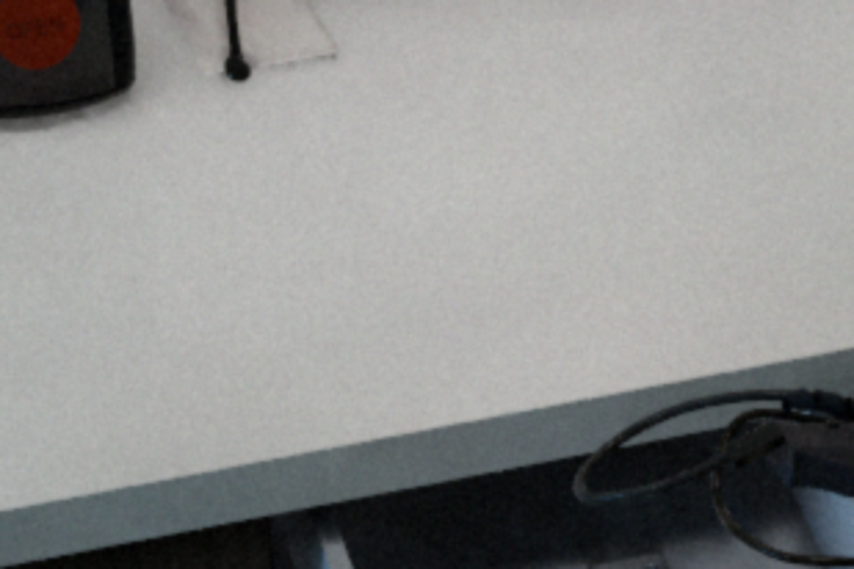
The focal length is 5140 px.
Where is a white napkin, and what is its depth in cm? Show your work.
Position in the image: (286, 29)
Opposite edges: (238, 35), (320, 21)
Apparent size = √((320 - 238)² + (35 - 21)²) = 83 px
Actual size ≈ 5.1 cm
Distance = focal length · actual size / apparent size = 5140 · 5.1 / 83 = 315.8 cm
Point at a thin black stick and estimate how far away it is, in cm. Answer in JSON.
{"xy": [239, 64], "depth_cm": 307.3}
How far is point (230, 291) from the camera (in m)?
2.912
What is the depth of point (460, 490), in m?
3.018
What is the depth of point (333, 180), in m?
2.990
